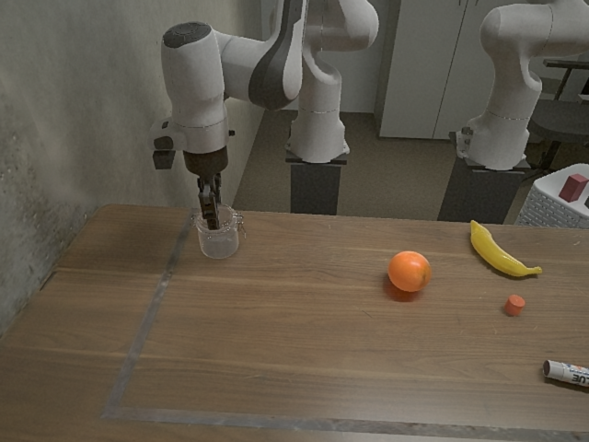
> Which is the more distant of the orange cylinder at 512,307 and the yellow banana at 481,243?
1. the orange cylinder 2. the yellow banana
2
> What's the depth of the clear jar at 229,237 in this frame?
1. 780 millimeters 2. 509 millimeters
1
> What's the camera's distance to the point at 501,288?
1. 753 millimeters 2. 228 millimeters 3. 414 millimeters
1
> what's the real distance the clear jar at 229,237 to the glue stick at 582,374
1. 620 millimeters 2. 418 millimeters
1
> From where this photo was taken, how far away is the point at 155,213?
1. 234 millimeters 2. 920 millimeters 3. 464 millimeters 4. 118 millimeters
2
